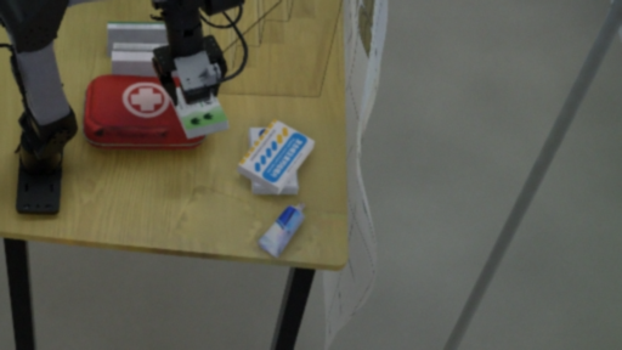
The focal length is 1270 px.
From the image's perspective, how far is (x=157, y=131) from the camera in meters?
2.131

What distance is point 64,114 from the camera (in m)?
1.983

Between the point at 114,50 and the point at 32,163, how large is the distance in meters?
0.269

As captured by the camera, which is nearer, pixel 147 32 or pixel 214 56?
pixel 214 56

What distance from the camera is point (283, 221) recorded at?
2091 millimetres

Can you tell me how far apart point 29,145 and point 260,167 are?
14.89 inches

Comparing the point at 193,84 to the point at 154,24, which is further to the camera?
the point at 154,24

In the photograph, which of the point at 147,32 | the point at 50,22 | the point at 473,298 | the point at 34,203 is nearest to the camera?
the point at 50,22

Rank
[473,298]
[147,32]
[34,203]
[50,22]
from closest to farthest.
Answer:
[50,22], [473,298], [34,203], [147,32]

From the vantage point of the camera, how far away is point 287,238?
2.085m

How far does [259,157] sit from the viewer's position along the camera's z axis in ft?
7.013

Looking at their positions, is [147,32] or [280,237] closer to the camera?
[280,237]

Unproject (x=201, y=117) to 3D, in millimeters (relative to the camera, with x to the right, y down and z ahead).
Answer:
(-176, -93, 2041)

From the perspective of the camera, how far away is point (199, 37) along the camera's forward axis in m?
1.995

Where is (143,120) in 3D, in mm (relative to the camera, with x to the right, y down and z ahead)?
(-280, -91, 2136)

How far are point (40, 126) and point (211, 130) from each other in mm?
268

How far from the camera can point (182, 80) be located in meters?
1.966

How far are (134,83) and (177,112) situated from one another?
155 millimetres

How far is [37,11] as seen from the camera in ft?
5.722

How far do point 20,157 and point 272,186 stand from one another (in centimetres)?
41.9

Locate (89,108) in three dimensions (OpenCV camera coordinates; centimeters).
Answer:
(-37.3, -11.1, 214.1)

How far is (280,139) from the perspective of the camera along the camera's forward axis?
216.5 centimetres
